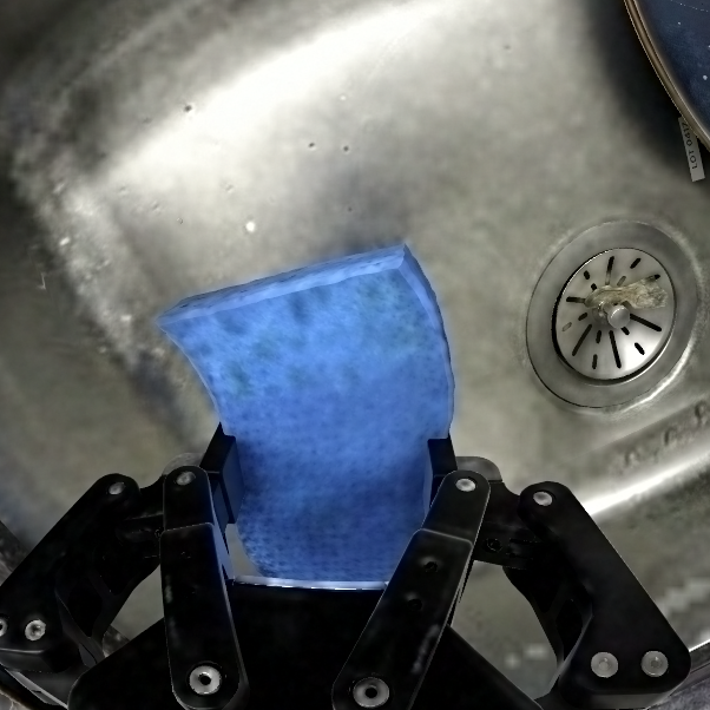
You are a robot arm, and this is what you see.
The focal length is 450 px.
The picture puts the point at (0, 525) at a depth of 125 millimeters.
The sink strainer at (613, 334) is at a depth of 243 millimeters.
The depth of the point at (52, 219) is 193 millimeters.
